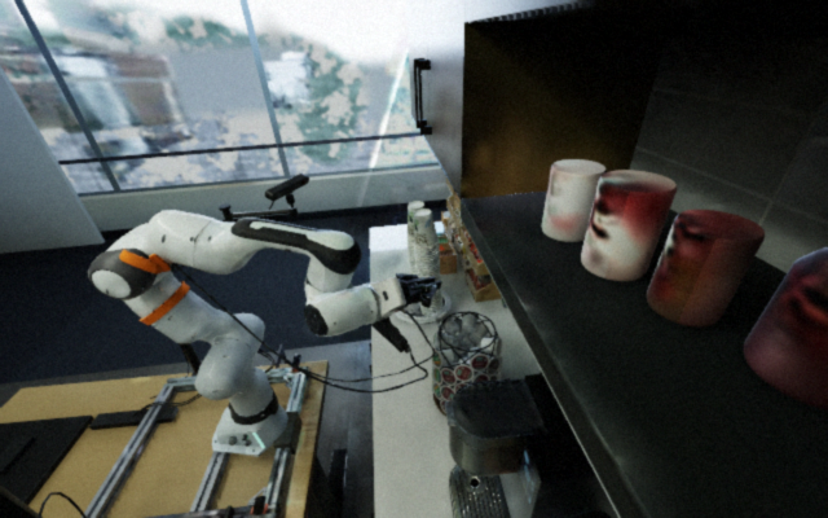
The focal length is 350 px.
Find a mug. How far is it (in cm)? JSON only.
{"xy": [628, 224], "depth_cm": 41.2}
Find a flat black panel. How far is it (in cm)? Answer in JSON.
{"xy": [69, 431], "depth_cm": 114.8}
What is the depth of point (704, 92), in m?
0.54
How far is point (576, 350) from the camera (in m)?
0.36
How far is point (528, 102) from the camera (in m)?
0.63
